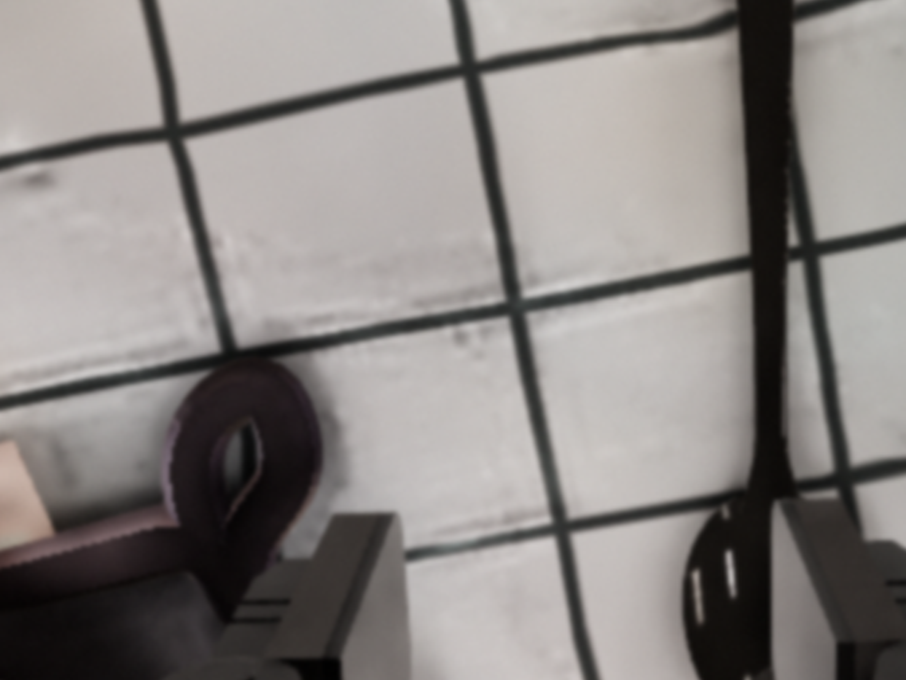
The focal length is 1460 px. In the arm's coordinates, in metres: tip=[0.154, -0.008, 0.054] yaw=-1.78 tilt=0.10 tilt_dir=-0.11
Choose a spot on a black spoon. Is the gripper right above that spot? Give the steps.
Black spoon: at (737, 592)
Going straight down, the gripper lands at: (593, 436)
Gap right in the image ~ 0.023 m
Gap up in the image ~ -0.027 m
Image right, in the arm's axes = (cos(yaw), sin(yaw)) = (cos(-1.78), sin(-1.78)) = (-0.208, -0.978)
Image up, in the arm's axes = (-sin(yaw), cos(yaw)) = (0.978, -0.208)
Move = gap right * image right + gap up * image up = 0.023 * (-0.208, -0.978) + (-0.027) * (0.978, -0.208) = (-0.031, -0.017) m
New position = tip + move = (0.154, -0.008) + (-0.031, -0.017) = (0.123, -0.025) m
Distance to move = sqrt((-0.031)**2 + (-0.017)**2) = 0.035 m
Lined up (within 0.02 m)? 0.035 >= 0.02, so no
